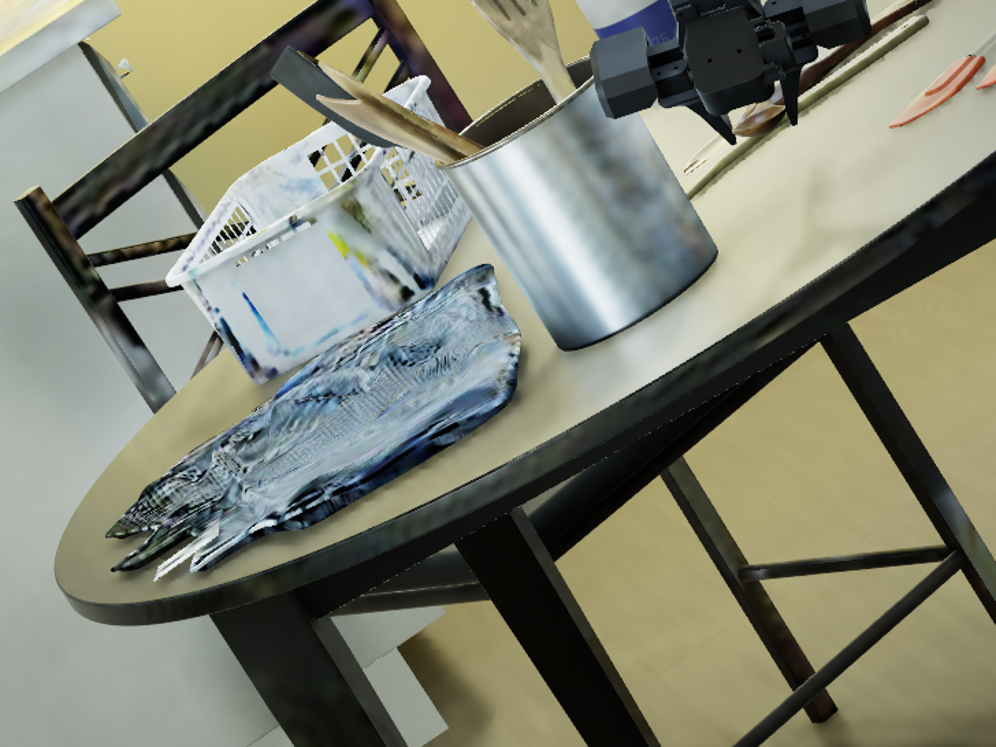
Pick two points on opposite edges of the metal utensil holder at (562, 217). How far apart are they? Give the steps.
Physical size ≈ 13.2 cm
Edge pixels: (501, 259), (660, 151)
Size in pixels = √((660 - 501)² + (259 - 151)²) = 192 px
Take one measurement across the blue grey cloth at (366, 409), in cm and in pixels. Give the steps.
Physical size ≈ 31.1 cm
Edge pixels: (151, 533), (516, 324)
Size in pixels = √((516 - 151)² + (533 - 324)²) = 421 px
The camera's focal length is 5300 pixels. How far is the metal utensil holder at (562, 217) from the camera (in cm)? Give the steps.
Distance = focal length · physical size / size in pixels = 5300 · 13.2 / 192 = 364.4 cm
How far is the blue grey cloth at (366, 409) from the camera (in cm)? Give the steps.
Distance = focal length · physical size / size in pixels = 5300 · 31.1 / 421 = 391.5 cm
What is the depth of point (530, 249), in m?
3.625
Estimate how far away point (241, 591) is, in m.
3.634
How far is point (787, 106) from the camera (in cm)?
356.2
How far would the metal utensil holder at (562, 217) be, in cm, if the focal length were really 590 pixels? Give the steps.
Distance = focal length · physical size / size in pixels = 590 · 13.2 / 192 = 40.6 cm
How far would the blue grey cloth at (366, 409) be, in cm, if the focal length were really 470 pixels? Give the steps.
Distance = focal length · physical size / size in pixels = 470 · 31.1 / 421 = 34.7 cm
